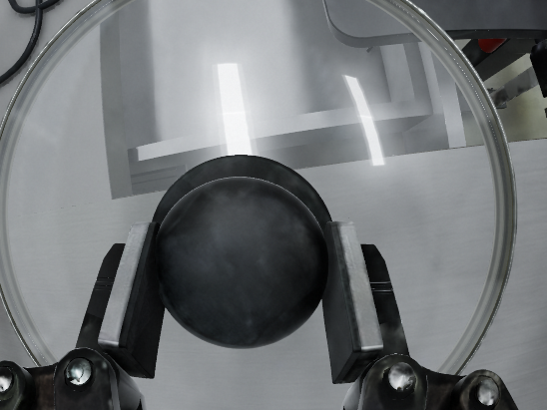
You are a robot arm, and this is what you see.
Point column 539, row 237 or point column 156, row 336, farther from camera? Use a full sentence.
Of the two, point column 539, row 237 and point column 156, row 336, the farther is point column 539, row 237.
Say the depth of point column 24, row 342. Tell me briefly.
The depth at point column 24, row 342 is 122 millimeters.
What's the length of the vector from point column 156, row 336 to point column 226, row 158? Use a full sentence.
The distance from point column 156, row 336 to point column 226, row 158 is 55 millimeters.
